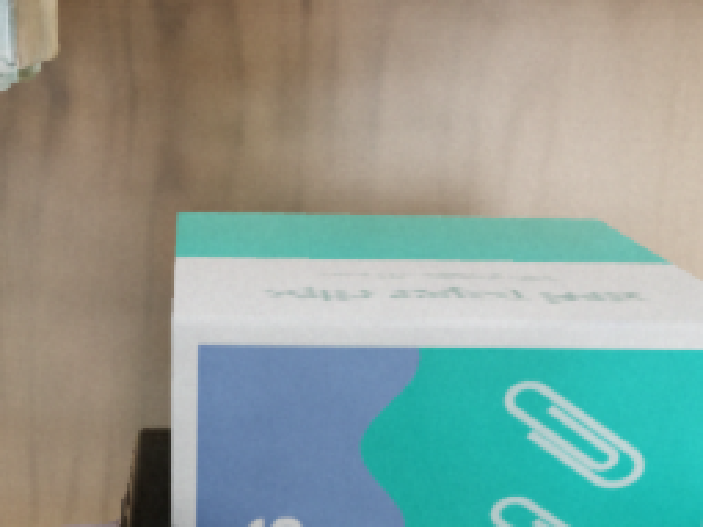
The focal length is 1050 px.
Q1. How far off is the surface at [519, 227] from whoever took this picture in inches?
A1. 6.8

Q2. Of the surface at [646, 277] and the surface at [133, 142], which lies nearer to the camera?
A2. surface at [646, 277]

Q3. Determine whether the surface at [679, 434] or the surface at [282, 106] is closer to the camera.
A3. surface at [679, 434]

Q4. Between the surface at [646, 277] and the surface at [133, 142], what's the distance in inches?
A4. 4.3

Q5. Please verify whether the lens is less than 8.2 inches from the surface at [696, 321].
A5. Yes

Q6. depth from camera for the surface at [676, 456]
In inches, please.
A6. 5.2

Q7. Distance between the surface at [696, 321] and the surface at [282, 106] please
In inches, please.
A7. 4.3

